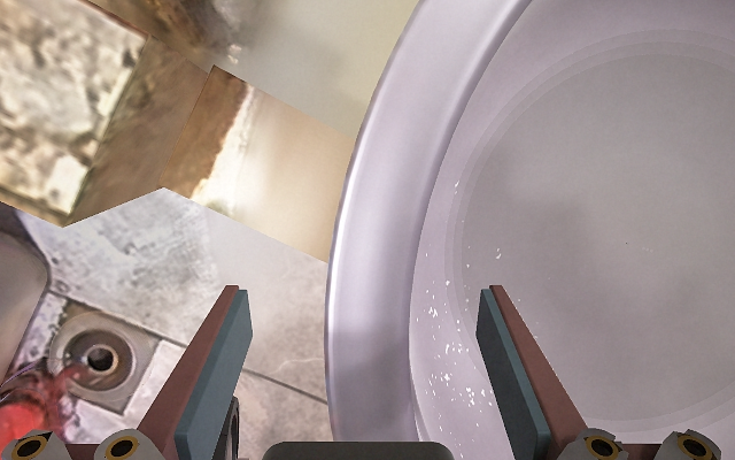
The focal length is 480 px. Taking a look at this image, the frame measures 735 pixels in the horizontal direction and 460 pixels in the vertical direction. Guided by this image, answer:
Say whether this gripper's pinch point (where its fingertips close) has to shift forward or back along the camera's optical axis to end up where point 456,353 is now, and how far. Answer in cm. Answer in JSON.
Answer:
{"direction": "forward", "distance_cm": 12.2}

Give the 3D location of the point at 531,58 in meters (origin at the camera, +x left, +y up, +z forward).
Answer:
(-0.090, 0.095, 0.267)

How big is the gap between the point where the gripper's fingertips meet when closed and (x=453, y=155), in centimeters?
12.6

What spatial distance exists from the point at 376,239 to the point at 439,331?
0.521ft

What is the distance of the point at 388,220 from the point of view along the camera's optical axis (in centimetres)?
14.5

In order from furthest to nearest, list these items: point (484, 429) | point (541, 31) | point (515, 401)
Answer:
point (484, 429) → point (541, 31) → point (515, 401)

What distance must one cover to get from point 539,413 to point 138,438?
87mm

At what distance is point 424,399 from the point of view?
0.753ft

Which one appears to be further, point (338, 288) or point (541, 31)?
point (541, 31)

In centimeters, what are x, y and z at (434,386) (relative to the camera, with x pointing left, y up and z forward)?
(-3.7, -8.5, 26.3)

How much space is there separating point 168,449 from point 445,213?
209 mm

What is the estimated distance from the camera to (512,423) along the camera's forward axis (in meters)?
0.124

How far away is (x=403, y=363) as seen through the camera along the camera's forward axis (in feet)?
0.510

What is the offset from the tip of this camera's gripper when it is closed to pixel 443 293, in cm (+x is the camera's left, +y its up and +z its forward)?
(-4.7, -1.6, 11.8)

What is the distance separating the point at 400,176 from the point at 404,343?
0.054 meters

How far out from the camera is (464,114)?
258 mm

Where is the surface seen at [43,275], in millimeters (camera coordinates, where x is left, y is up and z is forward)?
(332, -46, 495)

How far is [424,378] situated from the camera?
9.76 inches

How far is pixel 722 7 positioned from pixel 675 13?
25 mm

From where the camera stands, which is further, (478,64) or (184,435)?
(478,64)

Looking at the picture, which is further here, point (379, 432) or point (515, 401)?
point (379, 432)

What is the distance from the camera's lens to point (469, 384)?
0.297m

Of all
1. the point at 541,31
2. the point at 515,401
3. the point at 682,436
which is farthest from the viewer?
the point at 541,31

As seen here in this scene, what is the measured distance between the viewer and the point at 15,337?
486 mm

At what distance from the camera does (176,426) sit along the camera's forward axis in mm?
108

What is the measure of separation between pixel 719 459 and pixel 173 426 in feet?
0.367

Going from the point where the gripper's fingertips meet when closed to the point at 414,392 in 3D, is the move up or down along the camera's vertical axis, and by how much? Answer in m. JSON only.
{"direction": "down", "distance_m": 0.045}
